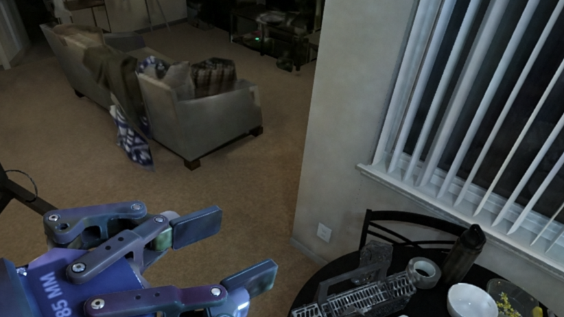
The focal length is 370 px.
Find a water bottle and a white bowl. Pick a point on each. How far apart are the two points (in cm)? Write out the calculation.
Water bottle: pixel (457, 255), depth ≈ 135.3 cm
White bowl: pixel (459, 307), depth ≈ 137.1 cm
Offset across the image ≈ 19.6 cm
Depth offset = 137.1 - 135.3 = 1.8 cm
Total distance = √(offset across the image² + depth offset²) = √(19.6² + 1.8²) = 19.7 cm
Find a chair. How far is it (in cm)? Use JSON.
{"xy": [413, 218], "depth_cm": 159.2}
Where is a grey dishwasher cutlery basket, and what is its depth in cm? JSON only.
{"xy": [375, 313], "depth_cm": 128.1}
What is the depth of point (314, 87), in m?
1.788
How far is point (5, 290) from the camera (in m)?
0.146
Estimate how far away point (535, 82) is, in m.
1.267
